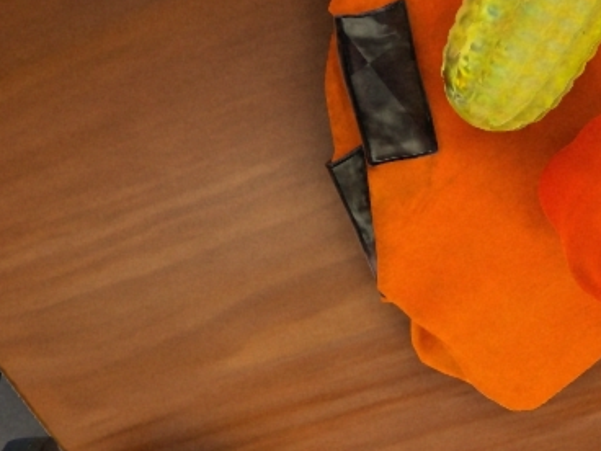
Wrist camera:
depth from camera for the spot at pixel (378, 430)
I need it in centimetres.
25 cm
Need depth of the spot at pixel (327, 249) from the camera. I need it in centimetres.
21 cm
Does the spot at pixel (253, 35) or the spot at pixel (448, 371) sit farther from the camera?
the spot at pixel (448, 371)
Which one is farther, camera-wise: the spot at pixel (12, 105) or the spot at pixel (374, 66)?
the spot at pixel (12, 105)
